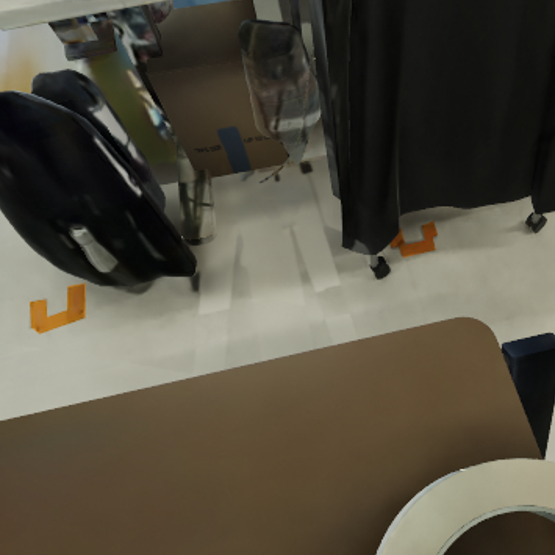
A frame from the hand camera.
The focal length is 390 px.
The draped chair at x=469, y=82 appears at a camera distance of 0.723 m.
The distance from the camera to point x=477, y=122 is 0.781 m.
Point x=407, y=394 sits 0.183 m from the camera.
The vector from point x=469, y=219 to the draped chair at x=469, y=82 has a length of 0.608 m.
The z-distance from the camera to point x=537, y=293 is 1.041 m.
